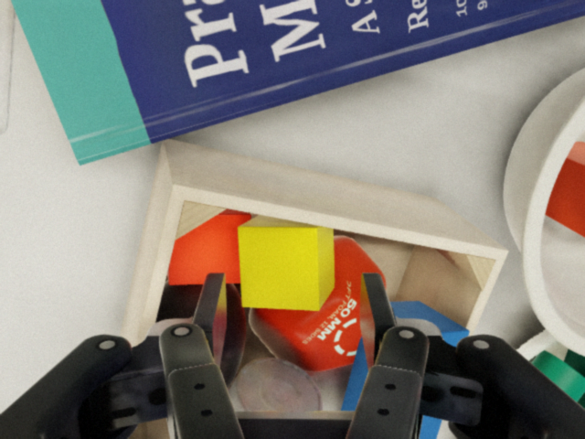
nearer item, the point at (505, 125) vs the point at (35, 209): The point at (35, 209).
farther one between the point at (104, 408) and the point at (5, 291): The point at (5, 291).
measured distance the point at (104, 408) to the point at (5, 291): 0.124 metres.
